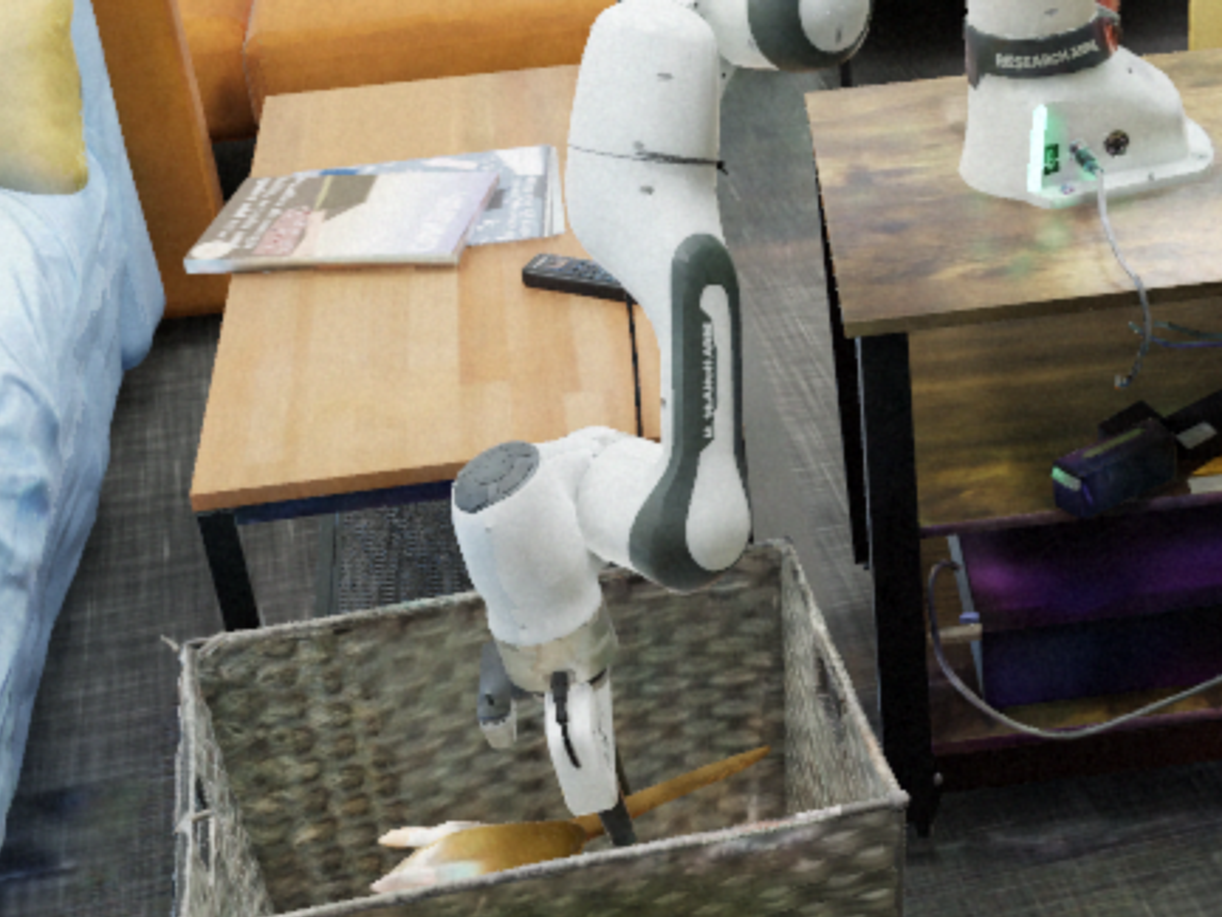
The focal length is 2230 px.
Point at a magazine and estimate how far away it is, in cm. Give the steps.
Pixel: (399, 210)
Edges: (211, 225), (479, 217)
Span in pixels = sqrt((479 - 211)^2 + (225 - 217)^2) = 268 px
Actual span: about 26.9 cm
Distance from the camera = focal length * actual span / span in pixels = 2230 * 26.9 / 268 = 223.8 cm
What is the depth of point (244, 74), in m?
3.026
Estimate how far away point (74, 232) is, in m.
2.494
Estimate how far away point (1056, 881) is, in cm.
207.3
